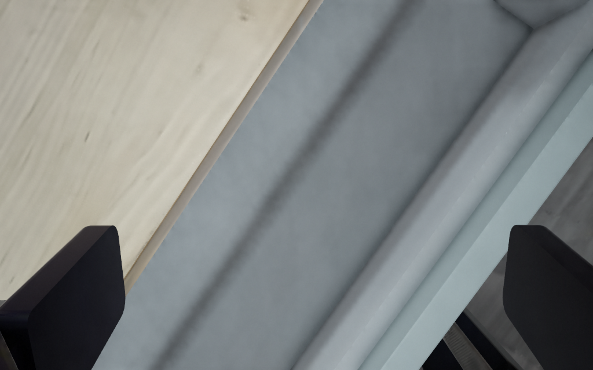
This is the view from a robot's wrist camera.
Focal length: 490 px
[request] depth from camera for the point at 370,26
Use mm.
[reply] approximately 365 mm
[request] How far from the camera would you say the point at 144,26 is (mm)?
[reply] approximately 214 mm
[request] depth of the point at 147,60
Use mm.
[reply] approximately 216 mm
[request] which one closer to camera, the point at 44,73 or the point at 111,356?
[reply] the point at 44,73
